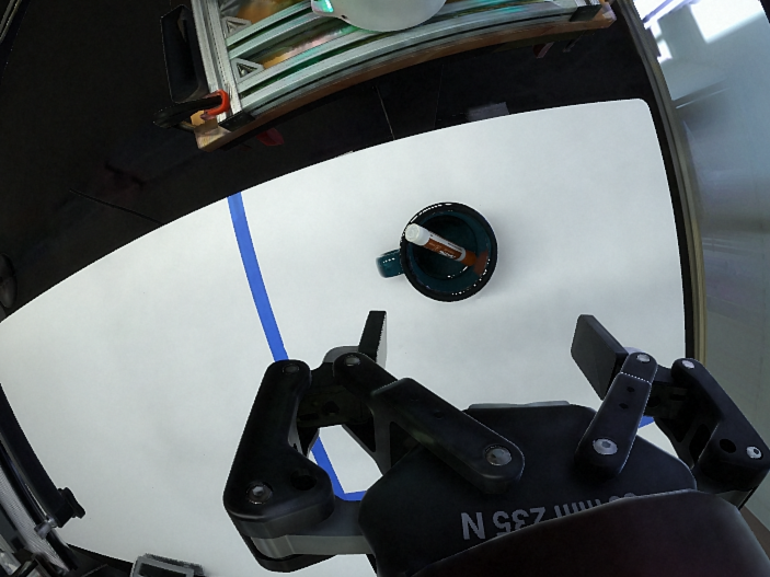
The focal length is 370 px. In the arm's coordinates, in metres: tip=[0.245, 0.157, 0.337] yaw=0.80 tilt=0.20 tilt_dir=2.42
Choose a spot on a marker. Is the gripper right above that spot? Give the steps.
Marker: at (445, 250)
Where the gripper would land: (442, 258)
Offset right in the picture ~ -0.001 m
Offset up in the picture ~ 0.016 m
Picture right, in the arm's axes = (cos(yaw), sin(yaw)) = (cos(0.80), sin(0.80)) = (0.697, 0.717)
Picture up, in the arm's axes = (-sin(yaw), cos(yaw)) = (-0.717, 0.697)
Move = offset right * picture right + offset up * picture up = -0.001 * (0.697, 0.717) + 0.016 * (-0.717, 0.697) = (-0.012, 0.010) m
Goal = tip + move = (0.245, 0.157) + (-0.012, 0.010) = (0.233, 0.167) m
Length of the move = sqrt((-0.012)**2 + 0.010**2) = 0.016 m
Lined up (within 0.02 m)? 0.016 < 0.02, so yes
